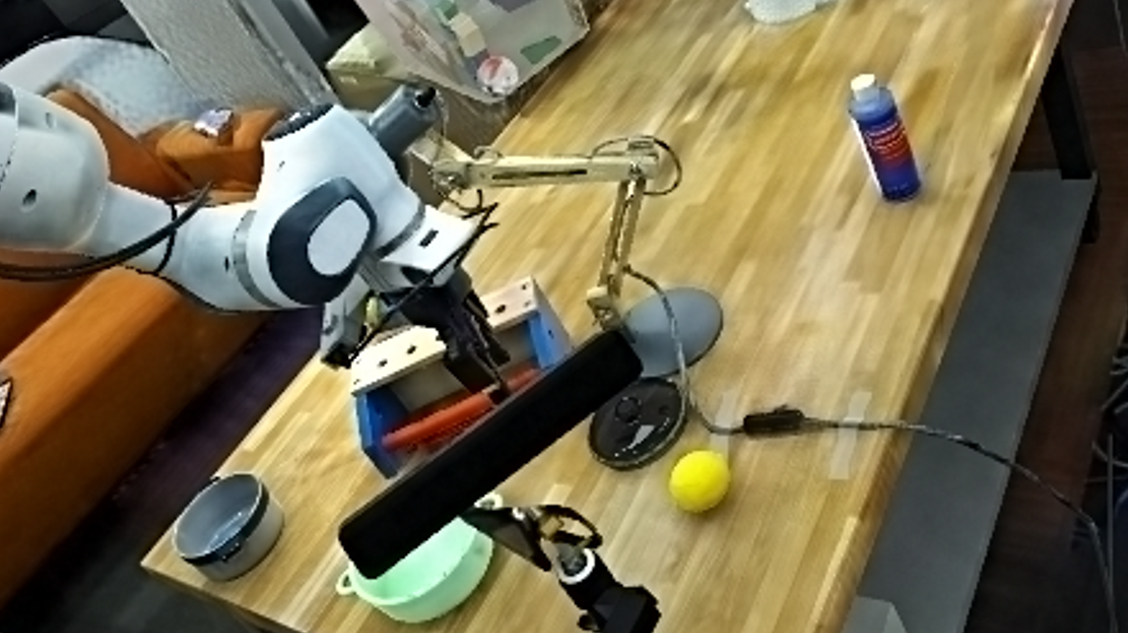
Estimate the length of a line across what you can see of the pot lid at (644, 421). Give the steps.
True size ≈ 11.9 cm
Edge pixels: (596, 458), (684, 391)
Size in pixels = √((684 - 596)² + (458 - 391)²) = 111 px
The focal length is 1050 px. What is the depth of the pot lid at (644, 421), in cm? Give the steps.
Distance from the camera = focal length × true size / size in pixels = 1050 × 11.9 / 111 = 112.6 cm
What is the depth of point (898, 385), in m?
1.05
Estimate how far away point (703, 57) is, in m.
1.79
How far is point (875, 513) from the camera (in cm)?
97.5
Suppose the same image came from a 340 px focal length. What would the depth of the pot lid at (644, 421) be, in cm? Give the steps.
Distance from the camera = focal length × true size / size in pixels = 340 × 11.9 / 111 = 36.5 cm
